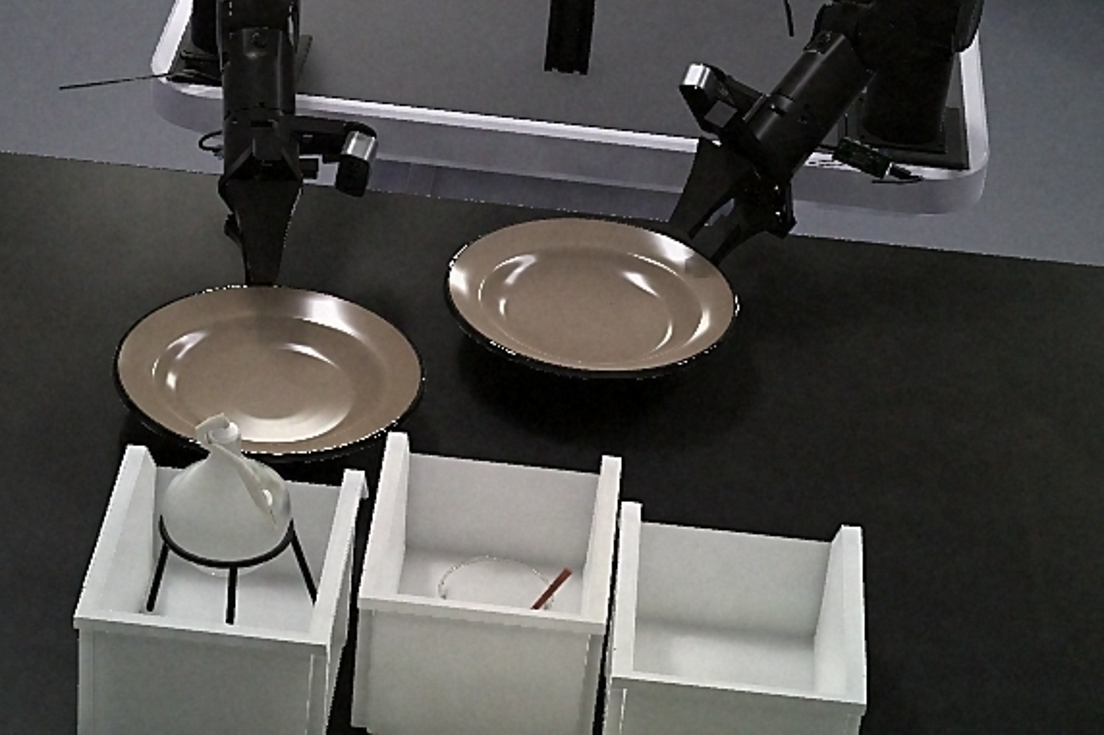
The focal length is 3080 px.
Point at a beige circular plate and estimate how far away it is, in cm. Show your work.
Location: (300, 352)
Edges: (119, 341), (418, 407)
Apparent size = √((418 − 119)² + (407 − 341)²) = 306 px
Physical size ≈ 23.0 cm
Depth = focal length × physical size / apparent size = 3080 × 23.0 / 306 = 231.5 cm
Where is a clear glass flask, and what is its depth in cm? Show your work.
Location: (242, 523)
Edges: (188, 466), (271, 549)
Apparent size = √((271 − 188)² + (549 − 466)²) = 117 px
Physical size ≈ 7.6 cm
Depth = focal length × physical size / apparent size = 3080 × 7.6 / 117 = 200.1 cm
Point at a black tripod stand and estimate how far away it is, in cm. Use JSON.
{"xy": [192, 558], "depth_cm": 194.0}
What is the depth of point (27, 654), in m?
2.04
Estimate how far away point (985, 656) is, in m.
2.12
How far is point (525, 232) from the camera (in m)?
2.46
